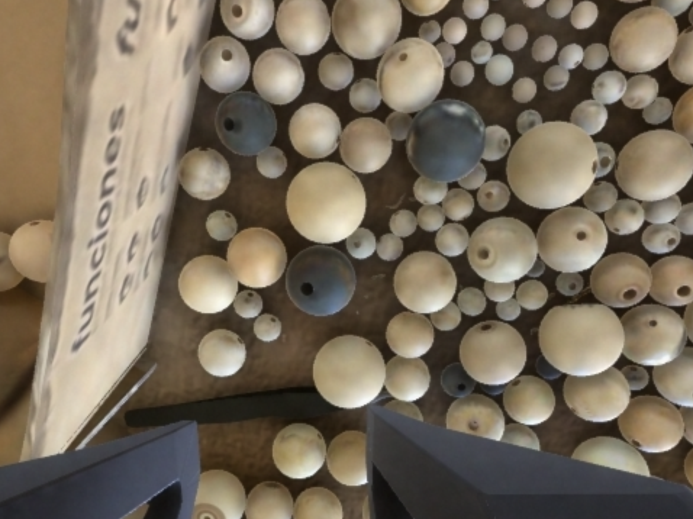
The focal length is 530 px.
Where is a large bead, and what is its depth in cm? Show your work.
Pixel: (496, 261)
Edges: (478, 226), (526, 273)
Size in the image = sqrt((526 - 478)^2 + (273 - 226)^2) = 67 px
Real size: about 2.5 cm
Depth = focal length * real size / size in the image = 530 * 2.5 / 67 = 19.8 cm
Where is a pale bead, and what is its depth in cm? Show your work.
Pixel: (319, 213)
Edges: (326, 162), (326, 243)
Size in the image = 243 - 162 = 81 px
Real size: about 2.9 cm
Depth = focal length * real size / size in the image = 530 * 2.9 / 81 = 19.0 cm
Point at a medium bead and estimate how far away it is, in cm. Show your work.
Pixel: (611, 284)
Edges: (621, 252), (621, 307)
Size in the image = 307 - 252 = 55 px
Real size: about 2.1 cm
Depth = focal length * real size / size in the image = 530 * 2.1 / 55 = 20.2 cm
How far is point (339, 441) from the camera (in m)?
0.24
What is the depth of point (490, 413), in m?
0.22
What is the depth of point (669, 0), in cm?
17.1
